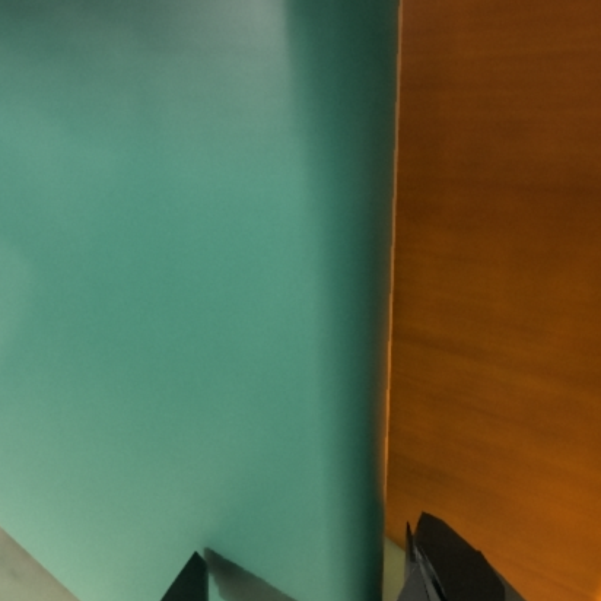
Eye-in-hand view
Input: For this image, determine the depth of the spot at (x=130, y=64). Report lengths in mm.
Output: 42 millimetres
Input: Quick one: depth of the spot at (x=563, y=3)? Report lengths in mm.
Output: 128 millimetres
Input: At what distance from the camera does the spot at (x=331, y=361) appear? Report lengths in mm.
Output: 52 millimetres
Input: Which has more distance from the camera: the spot at (x=18, y=220) or the spot at (x=579, y=495)?
Output: The spot at (x=579, y=495)
Input: does the spot at (x=305, y=444) sit closer to the lens than the spot at (x=177, y=524) does
Output: Yes
Input: Between the spot at (x=331, y=361) and the spot at (x=18, y=220), how far is it? Report lengths in mm.
Output: 65 millimetres
